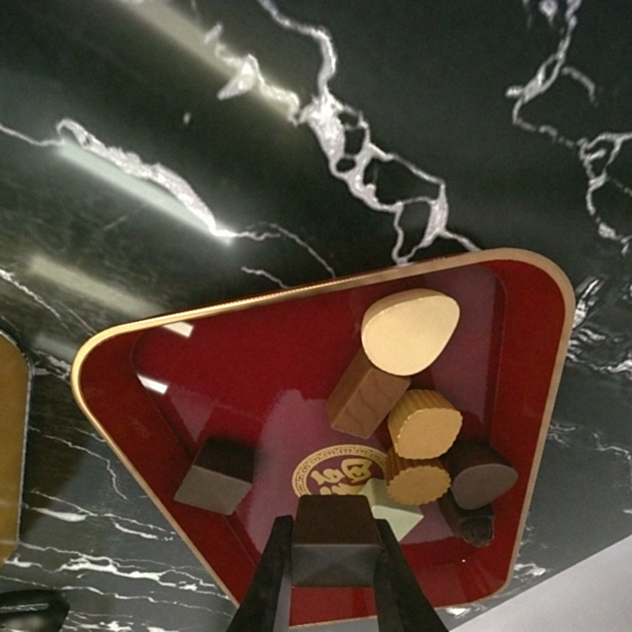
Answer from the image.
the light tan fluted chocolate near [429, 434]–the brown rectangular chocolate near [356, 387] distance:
1.5 inches.
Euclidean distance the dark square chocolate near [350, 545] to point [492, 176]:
4.8 inches.
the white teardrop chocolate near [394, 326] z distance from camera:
3.7 inches.
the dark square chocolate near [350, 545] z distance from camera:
3.3 inches.
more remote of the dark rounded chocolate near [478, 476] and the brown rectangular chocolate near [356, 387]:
The dark rounded chocolate.
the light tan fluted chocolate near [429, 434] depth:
4.5 inches.
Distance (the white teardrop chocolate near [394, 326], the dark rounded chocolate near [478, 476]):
3.7 inches.
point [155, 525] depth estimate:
6.8 inches.
